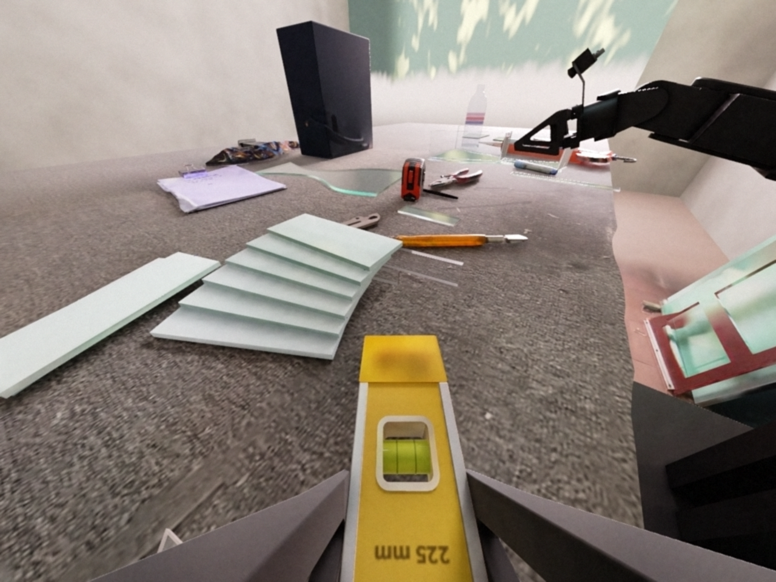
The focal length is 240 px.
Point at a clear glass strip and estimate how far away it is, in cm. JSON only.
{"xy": [419, 261], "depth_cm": 24.7}
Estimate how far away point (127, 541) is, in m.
0.104
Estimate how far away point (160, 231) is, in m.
0.347
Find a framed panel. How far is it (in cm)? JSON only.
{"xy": [729, 278], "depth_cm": 98.6}
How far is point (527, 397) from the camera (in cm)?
15.4
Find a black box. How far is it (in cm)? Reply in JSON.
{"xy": [311, 70], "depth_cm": 63.3}
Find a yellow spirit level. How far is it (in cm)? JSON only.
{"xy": [409, 512], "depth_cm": 7.2}
